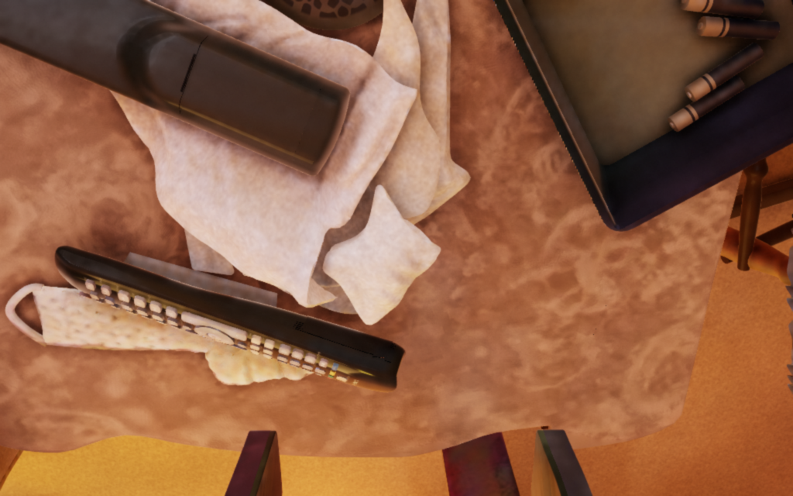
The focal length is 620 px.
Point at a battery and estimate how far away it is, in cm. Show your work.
Position in the image: (719, 30)
Opposite edges: (697, 25), (779, 30)
Apparent size = sqrt((779 - 697)^2 + (30 - 25)^2) = 82 px
Physical size: about 4.6 cm
Distance = focal length * physical size / apparent size = 620 * 4.6 / 82 = 34.8 cm
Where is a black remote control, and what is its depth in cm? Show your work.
Position in the image: (144, 69)
Opposite edges: (152, 108), (190, 19)
Apparent size = sqrt((190 - 152)^2 + (108 - 19)^2) = 97 px
Physical size: about 5.0 cm
Distance = focal length * physical size / apparent size = 620 * 5.0 / 97 = 32.0 cm
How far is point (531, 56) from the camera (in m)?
0.312
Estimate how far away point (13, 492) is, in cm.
122.6
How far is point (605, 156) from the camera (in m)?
0.386
